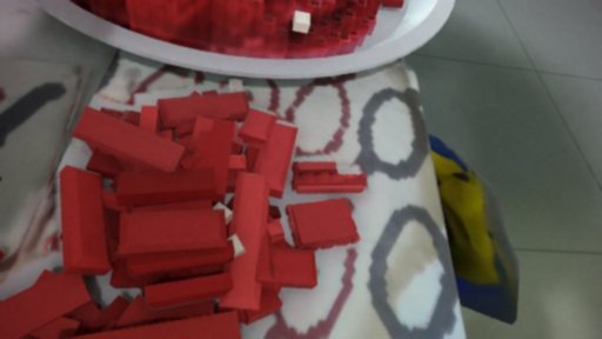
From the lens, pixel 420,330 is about 0.183 m away.
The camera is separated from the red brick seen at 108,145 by 0.188 m.
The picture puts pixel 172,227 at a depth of 0.160 m.
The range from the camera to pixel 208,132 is 0.204 m.
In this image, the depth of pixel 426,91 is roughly 1.535 m.
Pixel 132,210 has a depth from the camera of 0.168 m.
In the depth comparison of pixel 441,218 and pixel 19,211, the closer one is pixel 19,211.
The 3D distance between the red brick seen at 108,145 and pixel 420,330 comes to 0.167 m.
